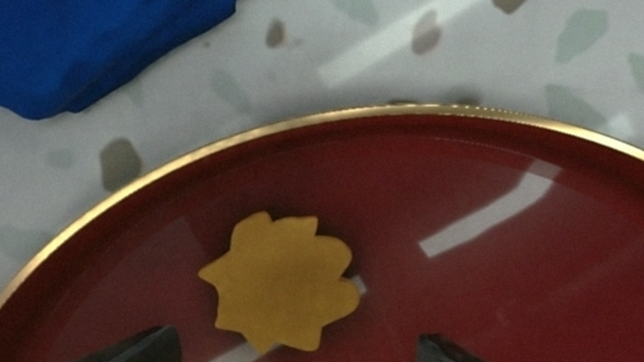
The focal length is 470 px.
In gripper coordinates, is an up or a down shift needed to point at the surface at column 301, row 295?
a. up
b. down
b
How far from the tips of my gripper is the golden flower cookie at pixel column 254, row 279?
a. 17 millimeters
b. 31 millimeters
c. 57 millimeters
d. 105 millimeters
b
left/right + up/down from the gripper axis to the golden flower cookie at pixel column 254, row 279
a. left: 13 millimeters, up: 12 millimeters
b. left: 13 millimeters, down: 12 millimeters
b
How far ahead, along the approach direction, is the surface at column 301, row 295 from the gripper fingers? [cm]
2.3 centimeters
